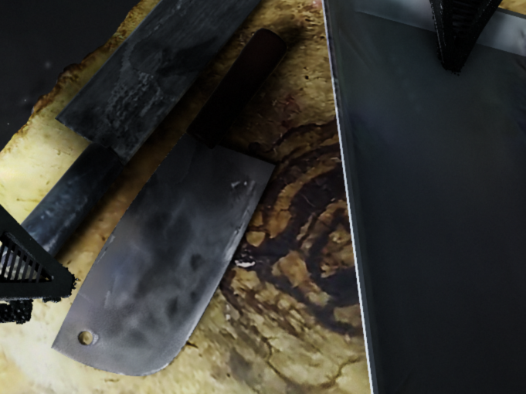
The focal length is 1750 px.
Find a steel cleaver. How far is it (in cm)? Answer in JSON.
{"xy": [129, 333], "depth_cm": 144.0}
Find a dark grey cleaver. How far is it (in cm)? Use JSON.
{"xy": [215, 6], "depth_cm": 154.3}
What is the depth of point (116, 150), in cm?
148.7
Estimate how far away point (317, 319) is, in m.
1.431
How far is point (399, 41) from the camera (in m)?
1.224
